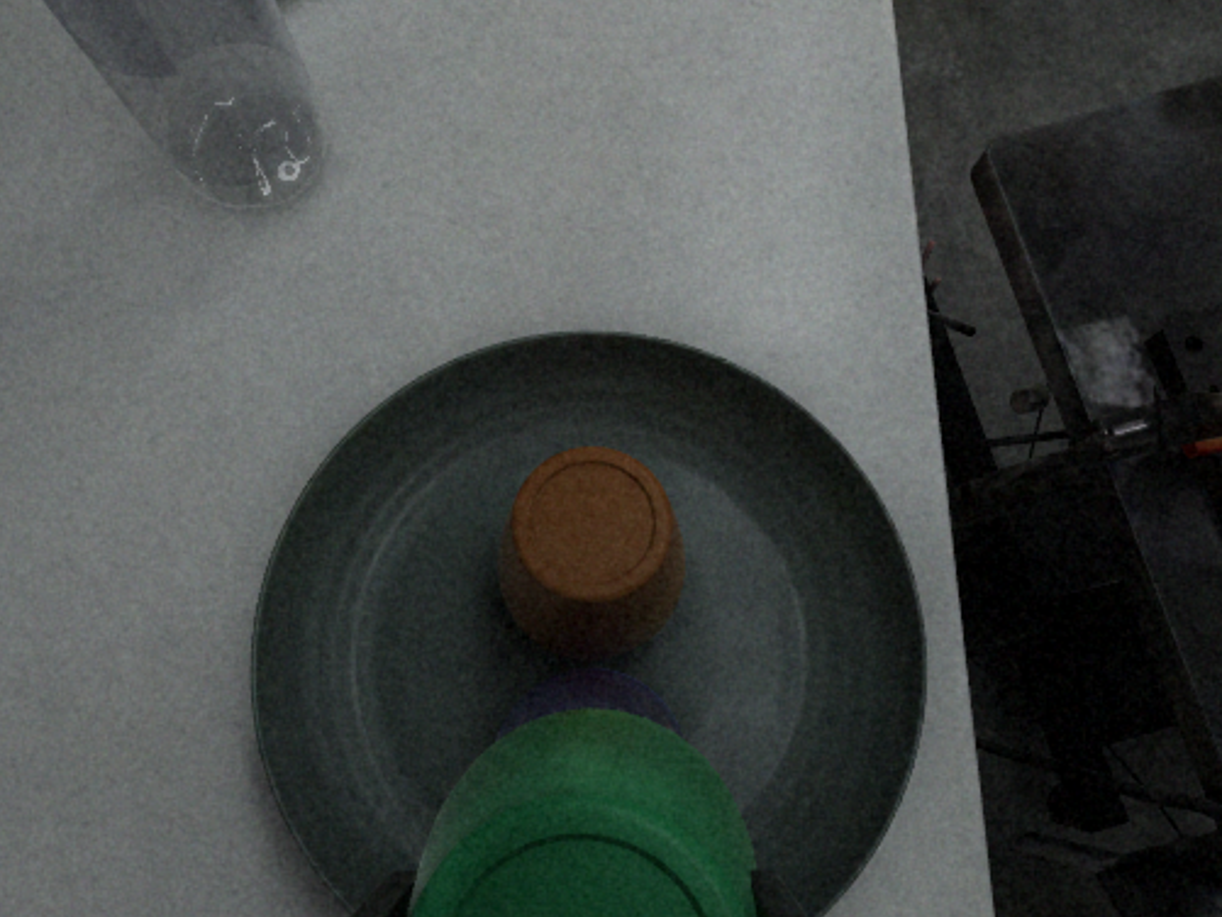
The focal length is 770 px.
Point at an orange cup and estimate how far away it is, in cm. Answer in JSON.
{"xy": [596, 510], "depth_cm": 24.3}
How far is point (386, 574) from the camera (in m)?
0.32
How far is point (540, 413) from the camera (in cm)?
32.7
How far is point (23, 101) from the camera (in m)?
0.36
